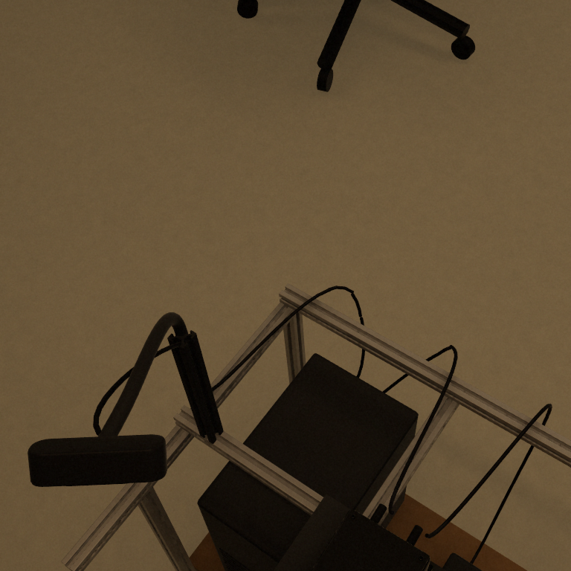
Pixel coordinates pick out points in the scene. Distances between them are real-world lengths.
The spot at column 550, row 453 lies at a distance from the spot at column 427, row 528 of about 37.6cm.
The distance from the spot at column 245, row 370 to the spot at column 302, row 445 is 11.6cm.
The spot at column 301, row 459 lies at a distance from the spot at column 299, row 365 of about 21.2cm.
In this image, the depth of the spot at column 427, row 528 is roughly 124.5cm.
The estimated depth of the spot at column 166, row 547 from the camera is 112.7cm.
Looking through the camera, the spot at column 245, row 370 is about 103.1cm away.
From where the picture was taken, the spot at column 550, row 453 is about 92.4cm away.
